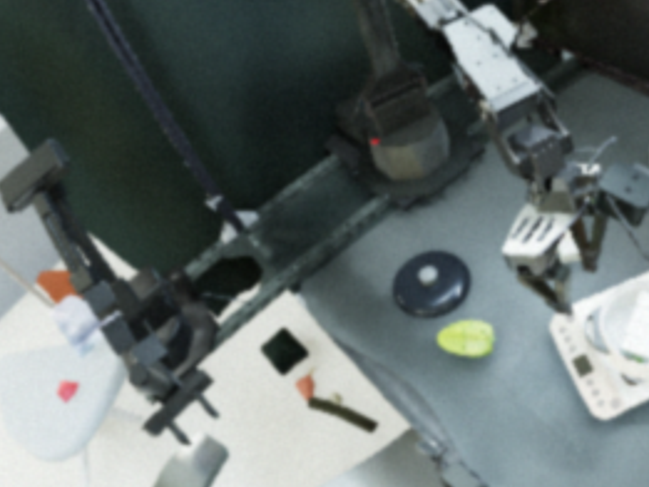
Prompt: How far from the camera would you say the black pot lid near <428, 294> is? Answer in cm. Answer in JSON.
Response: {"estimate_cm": 71}

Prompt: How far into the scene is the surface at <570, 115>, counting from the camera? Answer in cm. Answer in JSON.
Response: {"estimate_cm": 85}

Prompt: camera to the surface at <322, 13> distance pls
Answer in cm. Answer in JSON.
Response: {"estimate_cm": 88}

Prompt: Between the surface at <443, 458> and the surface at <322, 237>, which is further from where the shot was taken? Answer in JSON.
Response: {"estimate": "surface at <322, 237>"}

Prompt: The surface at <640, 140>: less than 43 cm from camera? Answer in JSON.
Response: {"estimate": false}

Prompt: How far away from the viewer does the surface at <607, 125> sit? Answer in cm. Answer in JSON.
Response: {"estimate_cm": 81}

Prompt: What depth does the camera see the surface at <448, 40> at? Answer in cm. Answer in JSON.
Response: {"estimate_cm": 44}

